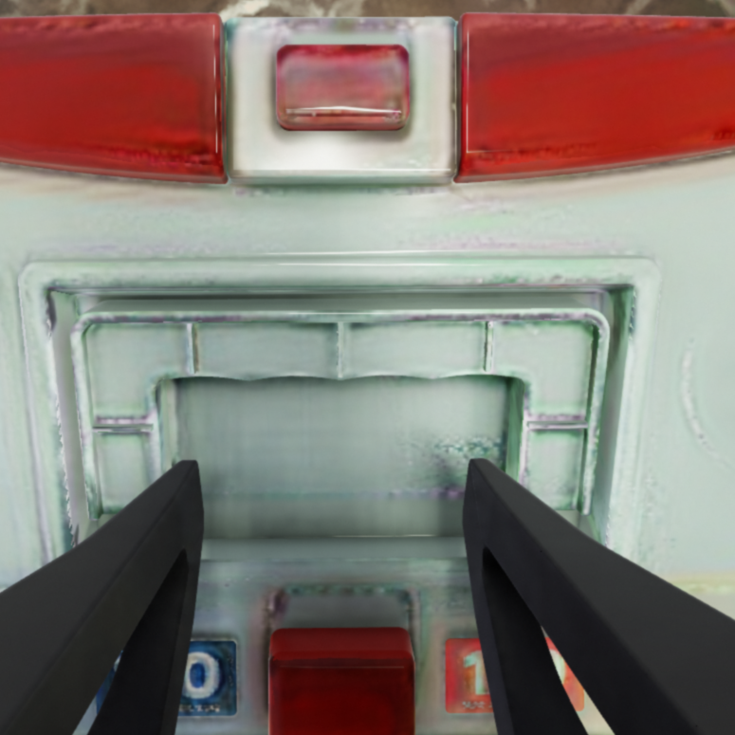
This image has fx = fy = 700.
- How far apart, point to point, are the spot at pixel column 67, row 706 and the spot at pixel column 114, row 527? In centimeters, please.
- My estimate is 2.7 centimeters.
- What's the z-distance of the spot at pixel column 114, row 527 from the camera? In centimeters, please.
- I'd estimate 8.7 centimeters.
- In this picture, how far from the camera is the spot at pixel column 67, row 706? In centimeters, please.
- I'd estimate 6.3 centimeters.
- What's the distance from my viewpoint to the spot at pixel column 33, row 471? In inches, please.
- Its depth is about 5.0 inches.
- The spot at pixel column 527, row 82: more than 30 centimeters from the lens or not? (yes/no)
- No
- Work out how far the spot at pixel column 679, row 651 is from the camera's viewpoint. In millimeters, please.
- 63 millimeters or so.
